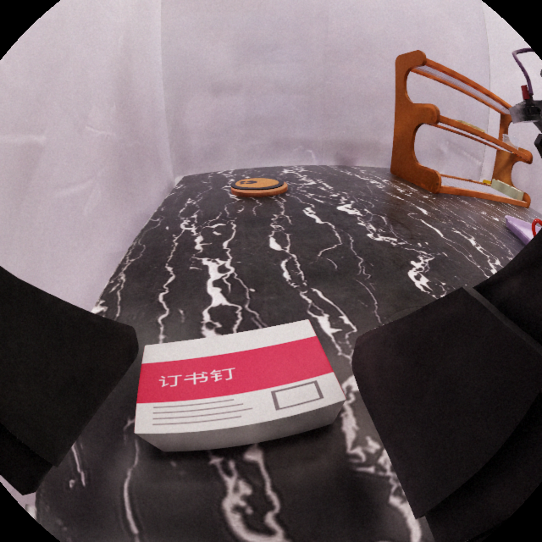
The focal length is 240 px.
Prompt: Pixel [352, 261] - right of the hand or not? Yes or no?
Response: Yes.

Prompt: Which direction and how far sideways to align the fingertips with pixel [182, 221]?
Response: Left: 3.7 inches.

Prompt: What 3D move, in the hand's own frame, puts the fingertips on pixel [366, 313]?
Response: Right: 2.8 inches, then down: 0.8 inches, then forward: 1.9 inches.

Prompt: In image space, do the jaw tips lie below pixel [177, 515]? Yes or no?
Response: No.

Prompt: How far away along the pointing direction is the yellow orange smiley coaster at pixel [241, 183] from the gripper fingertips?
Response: 12.8 inches.

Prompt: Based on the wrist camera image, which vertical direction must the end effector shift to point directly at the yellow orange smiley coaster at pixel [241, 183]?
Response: Up.

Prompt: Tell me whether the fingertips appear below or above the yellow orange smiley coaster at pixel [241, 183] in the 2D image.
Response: Below.

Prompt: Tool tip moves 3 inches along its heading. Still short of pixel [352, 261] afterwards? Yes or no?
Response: Yes.

